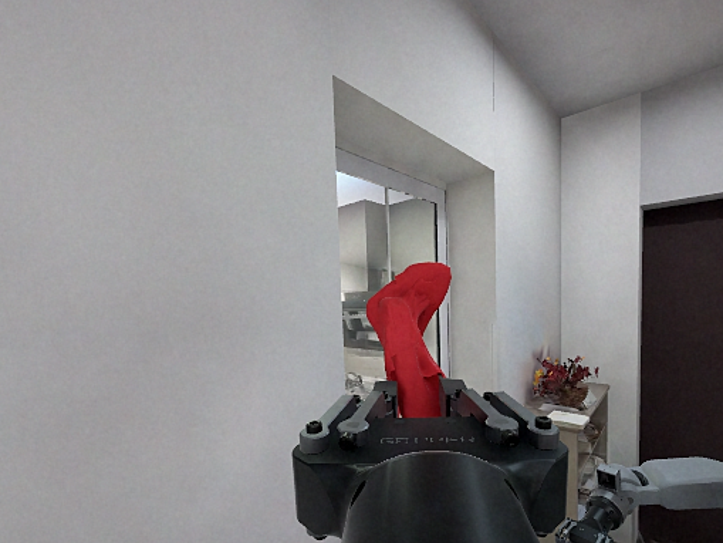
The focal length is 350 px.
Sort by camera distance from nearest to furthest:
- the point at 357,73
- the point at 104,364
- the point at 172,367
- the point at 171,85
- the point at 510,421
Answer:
1. the point at 510,421
2. the point at 104,364
3. the point at 172,367
4. the point at 171,85
5. the point at 357,73

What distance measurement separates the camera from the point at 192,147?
2.291ft

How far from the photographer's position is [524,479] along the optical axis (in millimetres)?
90

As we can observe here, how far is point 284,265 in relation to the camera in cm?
79.7

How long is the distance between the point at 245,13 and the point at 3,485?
0.871 m

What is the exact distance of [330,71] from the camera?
947 mm

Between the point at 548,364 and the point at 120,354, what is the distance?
1.660m

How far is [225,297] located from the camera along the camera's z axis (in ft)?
2.295

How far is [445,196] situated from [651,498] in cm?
137.9

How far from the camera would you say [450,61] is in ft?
4.469

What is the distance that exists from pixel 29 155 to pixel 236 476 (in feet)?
1.953

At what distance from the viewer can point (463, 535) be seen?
0.179 ft

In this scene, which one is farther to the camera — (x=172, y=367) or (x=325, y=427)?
(x=172, y=367)

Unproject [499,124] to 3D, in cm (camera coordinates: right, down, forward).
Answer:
(63.9, -62.0, 163.0)

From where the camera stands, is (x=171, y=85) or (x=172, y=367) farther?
(x=171, y=85)

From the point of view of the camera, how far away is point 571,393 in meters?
1.554

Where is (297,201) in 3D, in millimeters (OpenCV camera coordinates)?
(-128, -138, 839)
